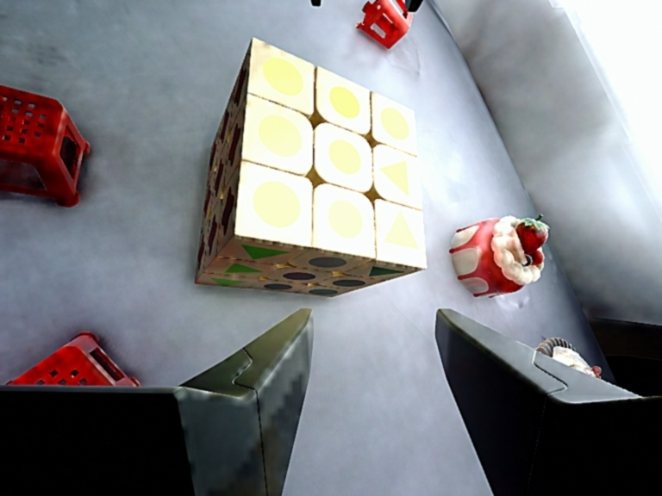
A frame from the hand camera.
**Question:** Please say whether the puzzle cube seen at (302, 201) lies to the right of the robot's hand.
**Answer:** No

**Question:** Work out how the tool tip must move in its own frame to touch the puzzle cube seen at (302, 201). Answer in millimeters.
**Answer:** Left: 26 mm / up: 36 mm / forward: 28 mm

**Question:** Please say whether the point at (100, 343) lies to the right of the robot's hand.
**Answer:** No

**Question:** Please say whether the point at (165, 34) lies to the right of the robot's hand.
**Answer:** No

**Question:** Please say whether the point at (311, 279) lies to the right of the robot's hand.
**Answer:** No

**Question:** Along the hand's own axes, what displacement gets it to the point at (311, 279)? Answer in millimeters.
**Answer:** Left: 27 mm / down: 10 mm / forward: 62 mm

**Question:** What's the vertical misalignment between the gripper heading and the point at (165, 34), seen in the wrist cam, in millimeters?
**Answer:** Up: 126 mm

